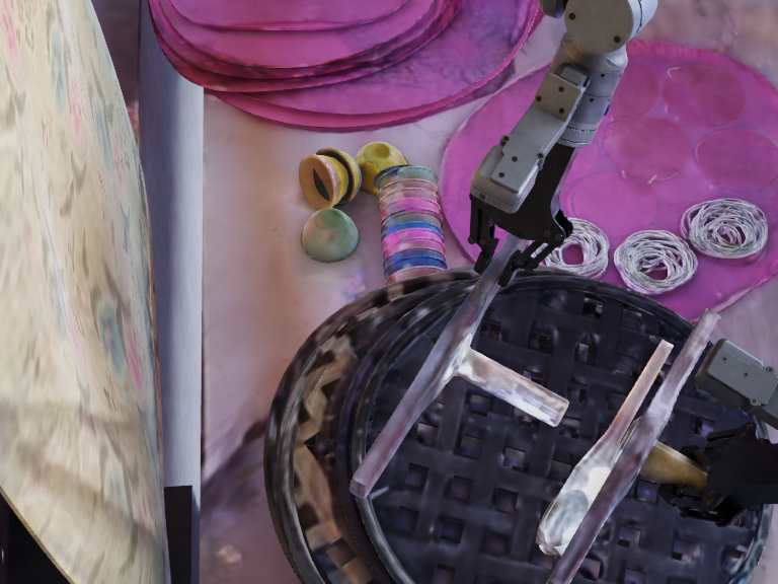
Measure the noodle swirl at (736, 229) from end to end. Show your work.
Actual size ≈ 8.2 cm
Opposite edges: (682, 229), (767, 229)
Size in the image = 767 − 682 = 85 px
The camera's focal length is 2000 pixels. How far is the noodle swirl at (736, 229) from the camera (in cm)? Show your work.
Distance = focal length × actual size ÷ size in the image = 2000 × 8.2 ÷ 85 = 192.9 cm
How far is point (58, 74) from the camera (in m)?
1.581
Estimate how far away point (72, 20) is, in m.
1.766
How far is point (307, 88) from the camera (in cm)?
209.4
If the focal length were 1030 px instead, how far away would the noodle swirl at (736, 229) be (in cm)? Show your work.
Distance = focal length × actual size ÷ size in the image = 1030 × 8.2 ÷ 85 = 99.4 cm
